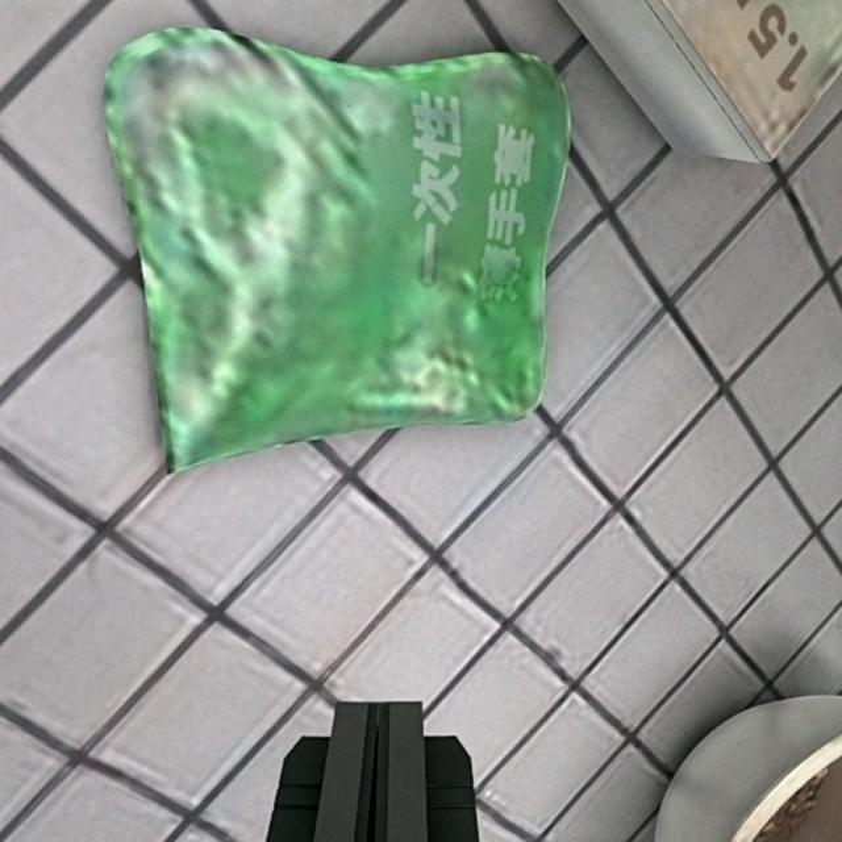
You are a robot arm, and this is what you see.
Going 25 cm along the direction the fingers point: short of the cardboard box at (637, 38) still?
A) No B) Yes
A
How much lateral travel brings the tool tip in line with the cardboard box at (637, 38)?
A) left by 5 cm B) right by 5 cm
B
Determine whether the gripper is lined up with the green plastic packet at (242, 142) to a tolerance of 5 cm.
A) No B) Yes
A
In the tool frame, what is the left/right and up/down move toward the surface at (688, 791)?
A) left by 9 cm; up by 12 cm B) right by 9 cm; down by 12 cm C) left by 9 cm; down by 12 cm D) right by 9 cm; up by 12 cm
B
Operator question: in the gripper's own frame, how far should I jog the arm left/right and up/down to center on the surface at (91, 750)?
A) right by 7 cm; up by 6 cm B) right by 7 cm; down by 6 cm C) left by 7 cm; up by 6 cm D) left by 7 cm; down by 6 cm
D
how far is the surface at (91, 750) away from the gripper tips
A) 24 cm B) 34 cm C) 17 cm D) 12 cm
D
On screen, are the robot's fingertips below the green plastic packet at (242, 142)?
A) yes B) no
A
